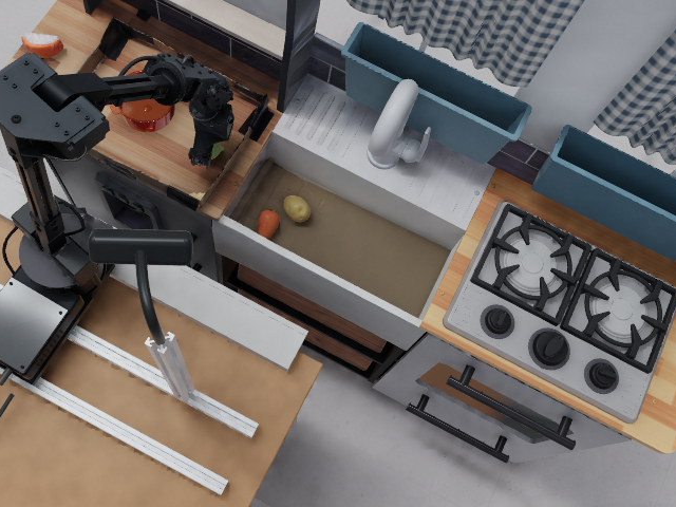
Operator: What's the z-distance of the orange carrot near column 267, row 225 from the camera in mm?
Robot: 1178
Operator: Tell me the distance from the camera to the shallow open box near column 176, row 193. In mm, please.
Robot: 1088
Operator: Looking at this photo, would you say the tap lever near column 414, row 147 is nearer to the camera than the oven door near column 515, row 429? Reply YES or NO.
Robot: YES
